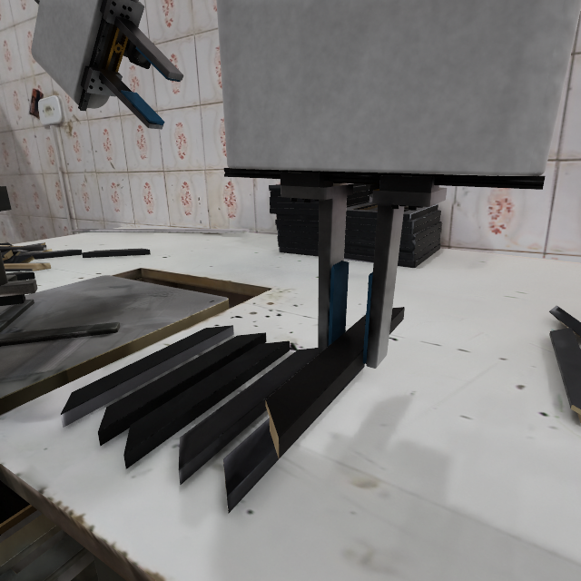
How far away does the spot at (233, 295) sit from the point where this was shot?
=> 68 centimeters.
Need the farther of the spot at (34, 210) and the spot at (234, 540) from the camera.
=> The spot at (34, 210).
Depth-wise, the spot at (385, 122) or the spot at (75, 542): which comes first?
=> The spot at (385, 122).
Along the viewing direction, how far away is the spot at (156, 518)?
=> 19 centimeters.
Find the depth of the spot at (123, 480).
=> 22 centimeters.
